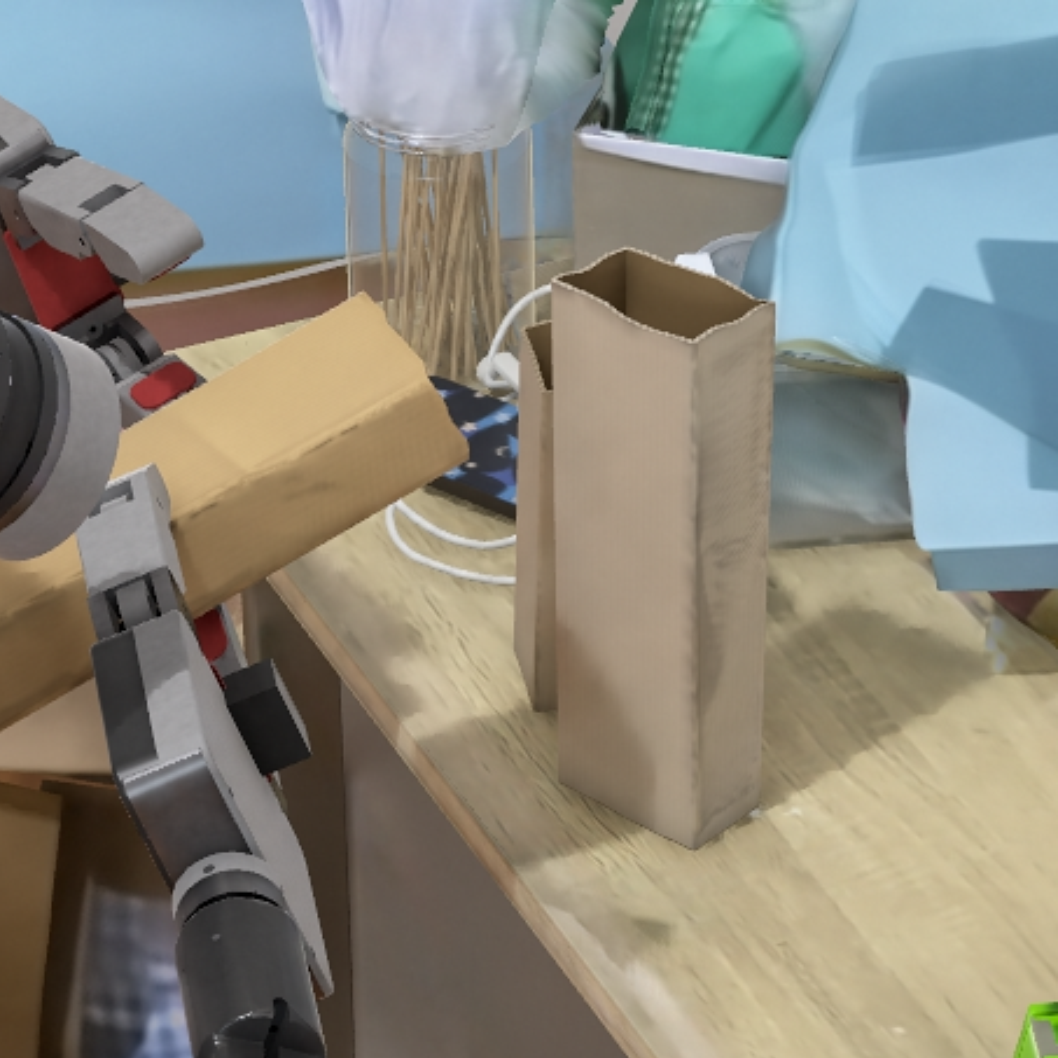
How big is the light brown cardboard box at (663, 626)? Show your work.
True size ≈ 28.2 cm
Opposite edges: (663, 259), (663, 835)
Size in pixels = 835 − 259 = 576 px
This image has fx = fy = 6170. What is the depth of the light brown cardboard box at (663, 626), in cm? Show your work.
Distance = focal length × true size ÷ size in pixels = 6170 × 28.2 ÷ 576 = 302.1 cm
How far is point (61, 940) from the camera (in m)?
3.99
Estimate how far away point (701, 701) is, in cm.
289.3
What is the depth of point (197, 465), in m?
2.74
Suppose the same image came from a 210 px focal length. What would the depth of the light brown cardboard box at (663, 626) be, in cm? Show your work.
Distance = focal length × true size ÷ size in pixels = 210 × 28.2 ÷ 576 = 10.3 cm
